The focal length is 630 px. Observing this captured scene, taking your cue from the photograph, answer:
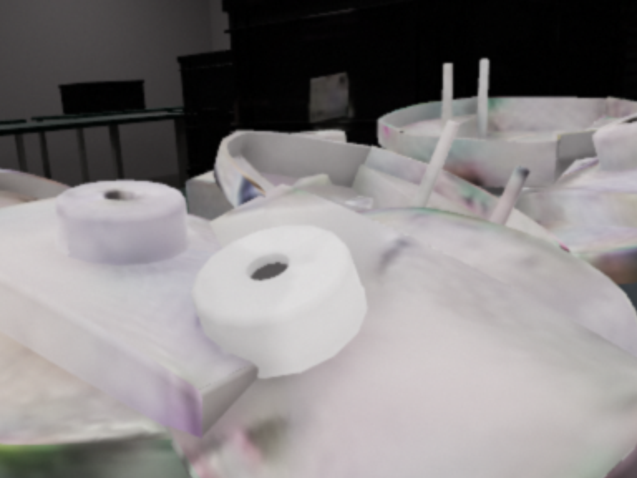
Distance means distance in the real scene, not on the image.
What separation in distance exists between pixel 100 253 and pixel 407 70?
3.045 feet

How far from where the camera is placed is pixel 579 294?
0.392 ft

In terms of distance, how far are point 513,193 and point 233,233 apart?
0.083 m

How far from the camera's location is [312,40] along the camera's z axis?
3.585 feet

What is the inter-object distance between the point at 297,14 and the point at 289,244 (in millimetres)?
1061

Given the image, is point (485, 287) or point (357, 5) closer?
point (485, 287)

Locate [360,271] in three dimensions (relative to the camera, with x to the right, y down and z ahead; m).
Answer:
(0.008, 0.006, 0.119)

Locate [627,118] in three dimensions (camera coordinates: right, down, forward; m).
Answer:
(0.104, -0.040, 0.231)

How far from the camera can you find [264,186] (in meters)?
0.196

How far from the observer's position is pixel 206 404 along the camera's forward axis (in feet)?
0.304

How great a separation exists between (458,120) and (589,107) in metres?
0.060

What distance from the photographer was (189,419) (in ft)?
0.308

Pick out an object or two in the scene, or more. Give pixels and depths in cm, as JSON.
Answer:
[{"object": "white housing", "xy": [77, 286], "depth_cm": 11.5}]

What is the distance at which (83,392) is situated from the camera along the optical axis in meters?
0.105

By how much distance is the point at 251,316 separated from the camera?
9.7 cm

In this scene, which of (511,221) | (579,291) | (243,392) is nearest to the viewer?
(243,392)

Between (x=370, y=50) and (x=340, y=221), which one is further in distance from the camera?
(x=370, y=50)

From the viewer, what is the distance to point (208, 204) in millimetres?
261
